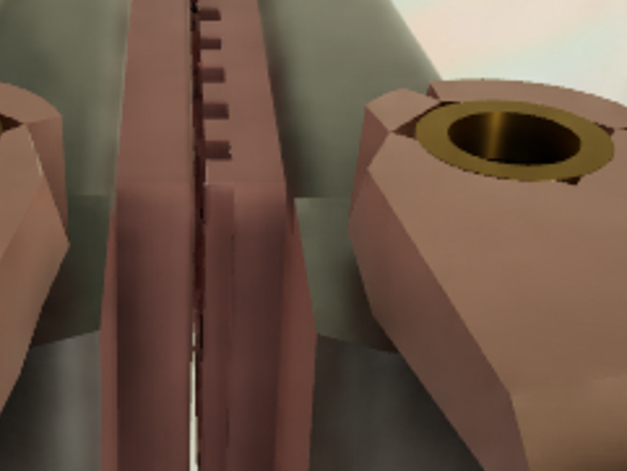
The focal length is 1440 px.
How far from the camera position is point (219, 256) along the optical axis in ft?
0.185

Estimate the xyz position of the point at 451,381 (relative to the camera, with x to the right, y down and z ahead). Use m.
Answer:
(0.003, 0.004, 0.037)

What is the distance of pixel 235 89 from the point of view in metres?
0.063

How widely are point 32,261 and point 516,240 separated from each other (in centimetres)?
1.3

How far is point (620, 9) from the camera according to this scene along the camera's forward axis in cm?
17.6

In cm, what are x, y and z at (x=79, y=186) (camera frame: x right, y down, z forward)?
(-0.9, -0.2, 5.2)

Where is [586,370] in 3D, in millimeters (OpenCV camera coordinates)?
(6, 3, 34)

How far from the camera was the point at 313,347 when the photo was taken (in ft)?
0.145

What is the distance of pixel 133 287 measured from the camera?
56 mm

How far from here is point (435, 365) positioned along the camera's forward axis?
3.8 centimetres

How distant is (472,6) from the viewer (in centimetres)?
17.5

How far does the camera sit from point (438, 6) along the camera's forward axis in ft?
0.574

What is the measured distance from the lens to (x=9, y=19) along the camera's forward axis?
67 mm
